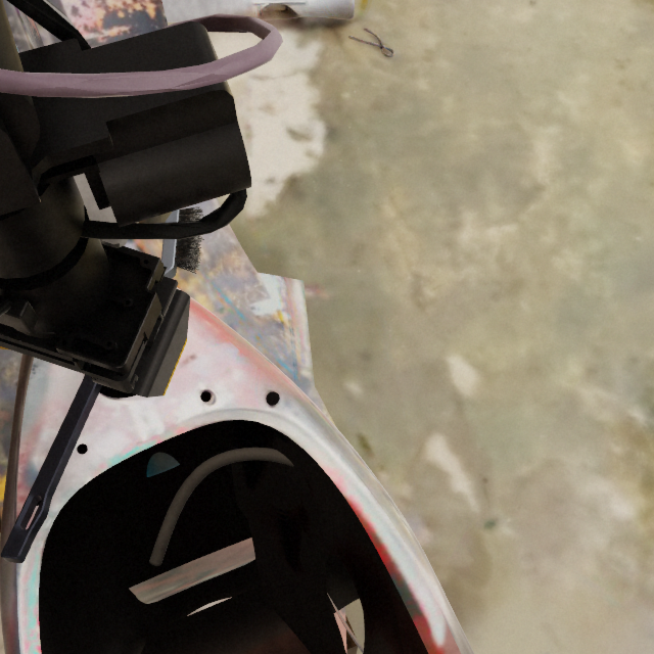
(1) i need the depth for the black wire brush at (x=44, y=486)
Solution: About 603 millimeters.
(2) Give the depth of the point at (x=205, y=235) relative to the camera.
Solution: About 1253 millimeters.
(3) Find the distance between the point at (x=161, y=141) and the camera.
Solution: About 421 millimeters.
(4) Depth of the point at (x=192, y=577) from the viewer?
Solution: About 888 millimeters.
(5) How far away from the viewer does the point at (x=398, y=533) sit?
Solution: About 606 millimeters.
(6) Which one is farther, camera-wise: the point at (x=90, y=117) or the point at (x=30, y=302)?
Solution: The point at (x=30, y=302).
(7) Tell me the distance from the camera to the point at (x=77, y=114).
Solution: About 403 millimeters.
